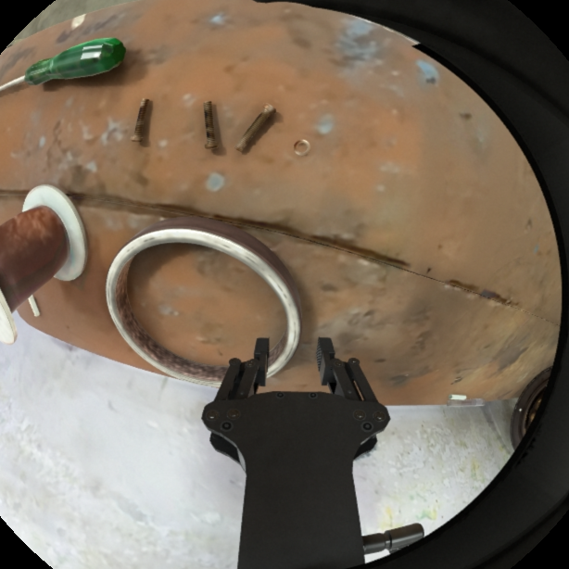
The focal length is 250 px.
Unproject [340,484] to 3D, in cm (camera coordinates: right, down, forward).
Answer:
(2.2, 7.7, 7.4)

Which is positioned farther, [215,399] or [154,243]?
[154,243]

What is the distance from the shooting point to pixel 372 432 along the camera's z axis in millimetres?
96

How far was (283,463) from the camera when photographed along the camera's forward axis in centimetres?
8.3

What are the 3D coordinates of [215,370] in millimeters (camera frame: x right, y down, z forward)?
(-69, 86, 234)

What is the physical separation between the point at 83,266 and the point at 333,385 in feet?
0.736

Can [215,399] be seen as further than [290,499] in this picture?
Yes

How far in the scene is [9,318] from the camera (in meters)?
0.086

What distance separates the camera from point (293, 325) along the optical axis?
177mm

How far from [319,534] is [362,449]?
59 mm

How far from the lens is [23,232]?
0.107 m

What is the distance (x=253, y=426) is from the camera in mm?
99

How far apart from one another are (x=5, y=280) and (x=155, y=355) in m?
0.154

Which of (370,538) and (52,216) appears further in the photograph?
(52,216)

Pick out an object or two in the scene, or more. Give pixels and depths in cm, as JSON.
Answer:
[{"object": "brown screw", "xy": [256, 123], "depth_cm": 11.9}, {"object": "green handled screwdriver", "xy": [117, 56], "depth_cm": 8.0}, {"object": "large round ring", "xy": [277, 359], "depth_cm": 20.1}]

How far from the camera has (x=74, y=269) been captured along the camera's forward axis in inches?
6.78

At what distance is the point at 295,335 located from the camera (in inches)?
7.20

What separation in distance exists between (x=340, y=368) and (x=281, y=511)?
0.291ft
